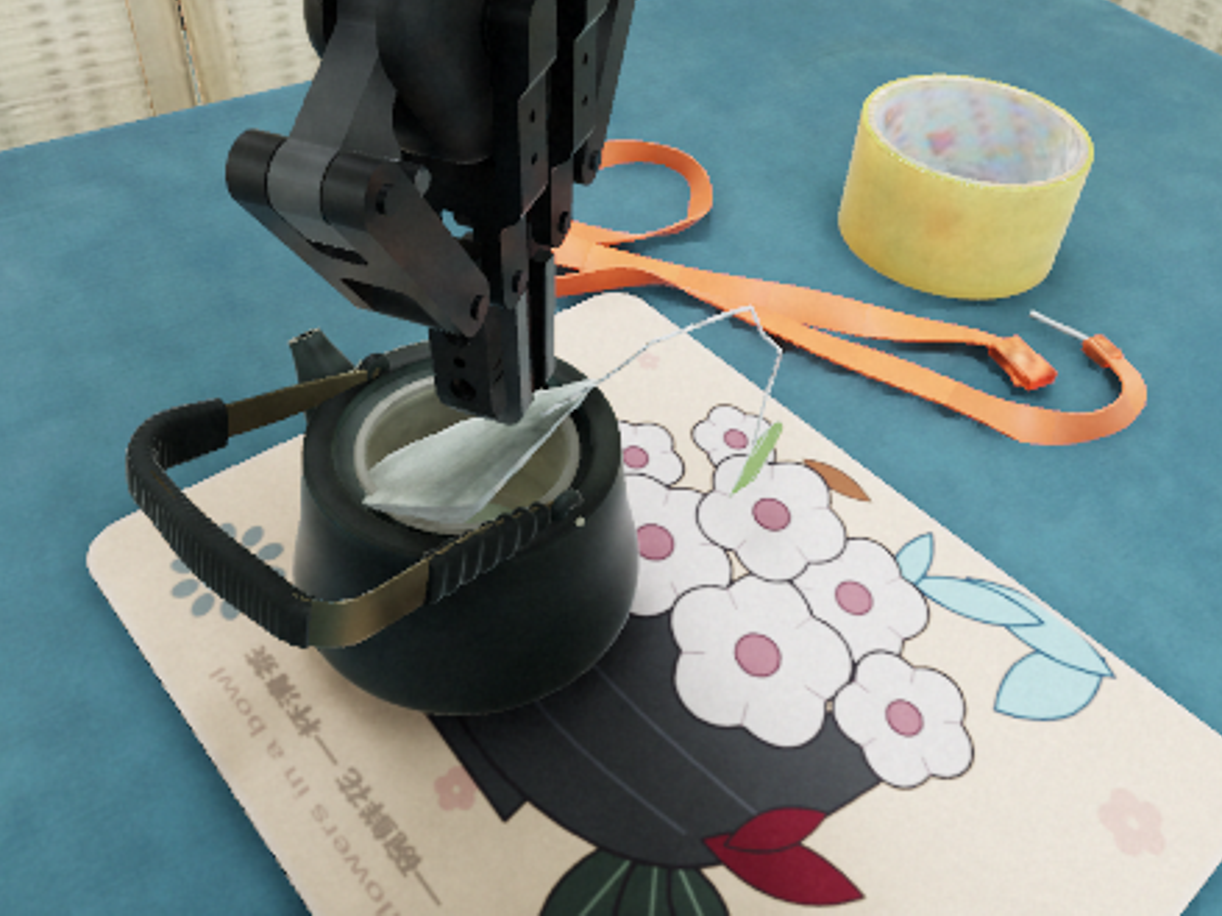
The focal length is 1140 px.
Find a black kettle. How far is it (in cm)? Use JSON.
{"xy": [541, 611], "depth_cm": 27.7}
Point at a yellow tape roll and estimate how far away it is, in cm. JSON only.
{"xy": [931, 146], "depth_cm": 50.0}
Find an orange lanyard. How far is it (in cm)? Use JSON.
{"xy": [783, 307], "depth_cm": 43.4}
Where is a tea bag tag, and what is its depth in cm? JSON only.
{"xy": [758, 452], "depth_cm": 33.8}
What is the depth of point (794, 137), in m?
0.536
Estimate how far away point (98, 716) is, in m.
0.292
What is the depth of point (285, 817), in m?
0.272
